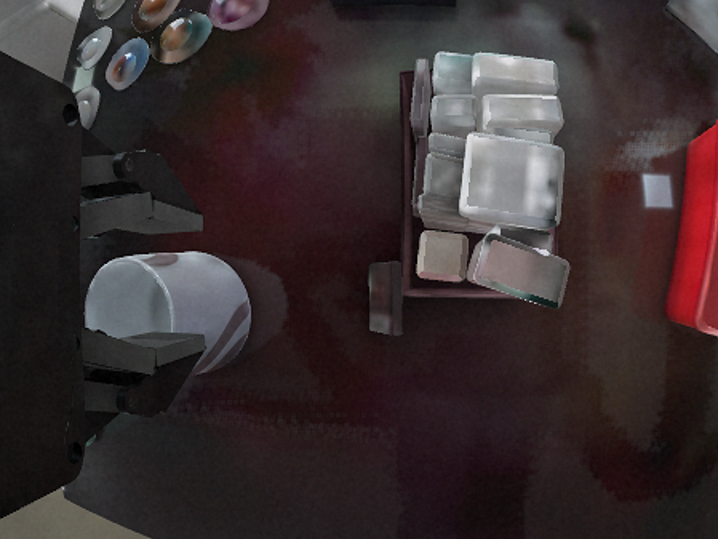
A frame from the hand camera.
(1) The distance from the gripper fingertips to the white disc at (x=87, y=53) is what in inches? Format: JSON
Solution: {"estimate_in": 15.7}
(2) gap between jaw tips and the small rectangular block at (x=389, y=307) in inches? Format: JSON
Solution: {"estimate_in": 5.2}
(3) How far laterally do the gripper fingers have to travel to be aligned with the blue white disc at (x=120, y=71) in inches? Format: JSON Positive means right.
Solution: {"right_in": -7.2}
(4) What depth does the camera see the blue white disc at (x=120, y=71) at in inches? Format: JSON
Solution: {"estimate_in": 14.0}
